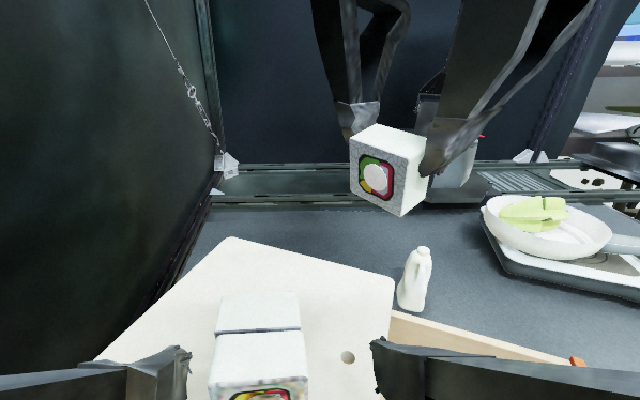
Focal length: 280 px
Query: The white block at (241, 382) or the sushi slice at (386, 185): which one is farther away from the camera?
Result: The sushi slice.
Query: What's the camera's distance to the spot at pixel (23, 143) (cm)? Roughly is fine.
Result: 15 cm.
Query: Now determine: the toy detergent jug at (415, 264) or the spot at pixel (286, 202), which is farther from the camera?
Result: The spot at pixel (286, 202).
